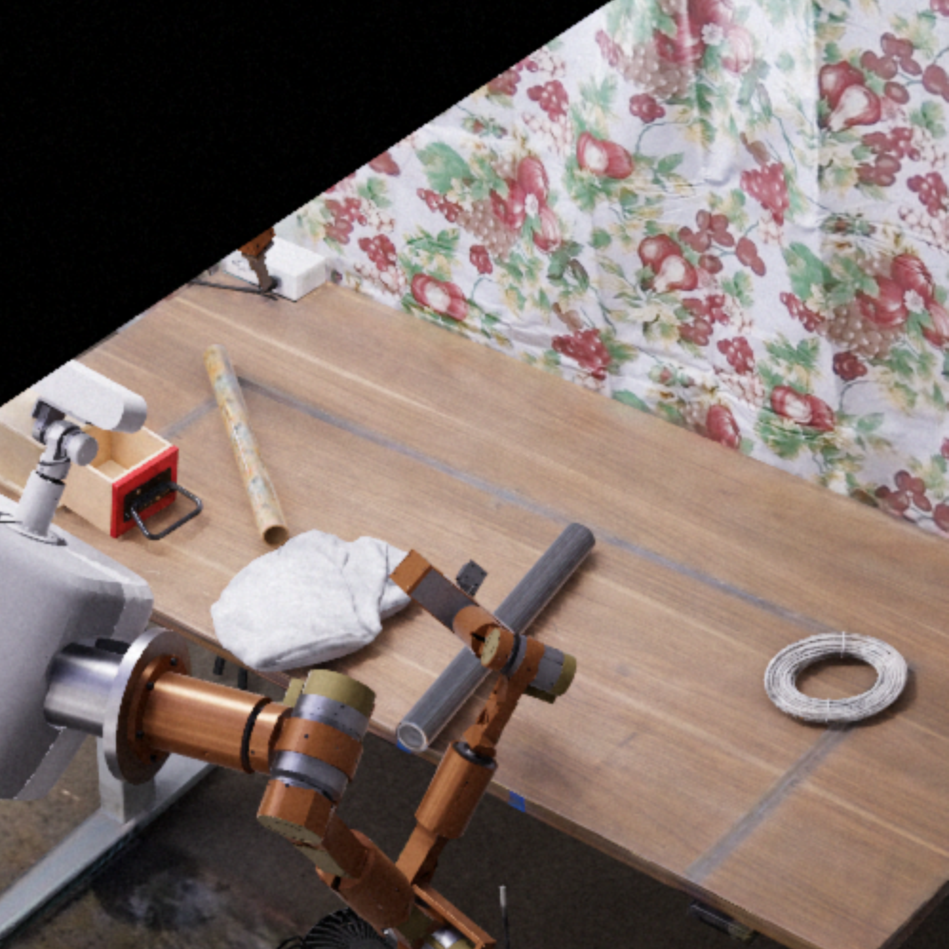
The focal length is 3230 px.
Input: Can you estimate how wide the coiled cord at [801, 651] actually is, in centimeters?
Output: About 17 centimetres
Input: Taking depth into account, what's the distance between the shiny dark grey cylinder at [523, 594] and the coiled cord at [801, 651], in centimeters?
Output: About 34 centimetres
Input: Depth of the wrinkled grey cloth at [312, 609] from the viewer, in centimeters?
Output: About 396 centimetres
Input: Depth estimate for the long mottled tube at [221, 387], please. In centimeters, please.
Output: About 440 centimetres
